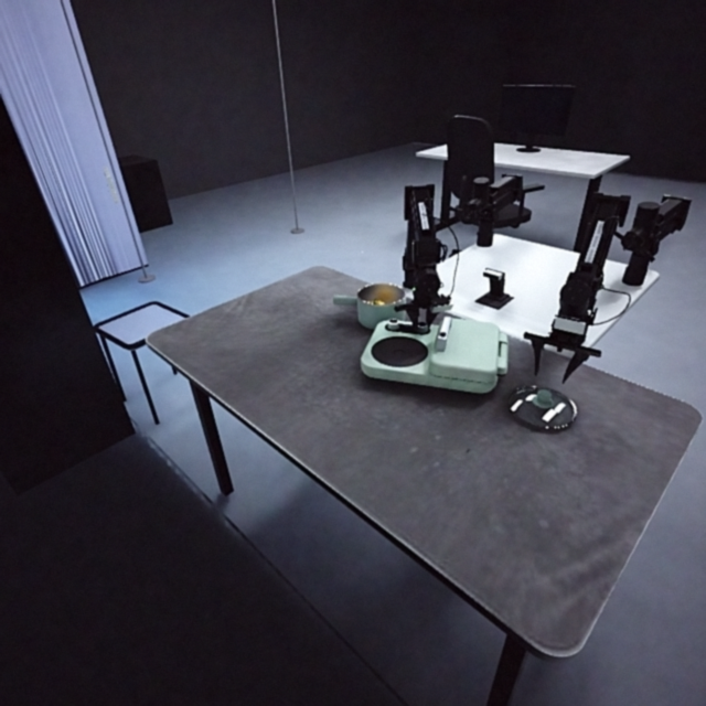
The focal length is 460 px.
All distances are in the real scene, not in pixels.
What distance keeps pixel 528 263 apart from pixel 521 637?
4.742 feet

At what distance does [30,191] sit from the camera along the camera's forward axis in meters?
1.580

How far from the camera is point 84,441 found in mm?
2049

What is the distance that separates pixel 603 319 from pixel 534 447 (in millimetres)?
664

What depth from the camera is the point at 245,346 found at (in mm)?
1422

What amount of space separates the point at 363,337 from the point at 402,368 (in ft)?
0.917

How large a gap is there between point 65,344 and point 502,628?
1838mm

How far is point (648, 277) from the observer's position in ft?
5.470

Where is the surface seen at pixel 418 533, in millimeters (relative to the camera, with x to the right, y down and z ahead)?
(122, 334, 856)

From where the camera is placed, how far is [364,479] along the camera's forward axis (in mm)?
968

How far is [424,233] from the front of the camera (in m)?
1.214

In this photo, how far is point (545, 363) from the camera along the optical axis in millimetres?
1291

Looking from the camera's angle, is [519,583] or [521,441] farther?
[521,441]

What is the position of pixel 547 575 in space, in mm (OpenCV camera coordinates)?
(329, 375, 780)

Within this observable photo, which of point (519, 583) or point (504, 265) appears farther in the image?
point (504, 265)

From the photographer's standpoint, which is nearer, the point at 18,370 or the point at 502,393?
the point at 502,393

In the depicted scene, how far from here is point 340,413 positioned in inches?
45.15
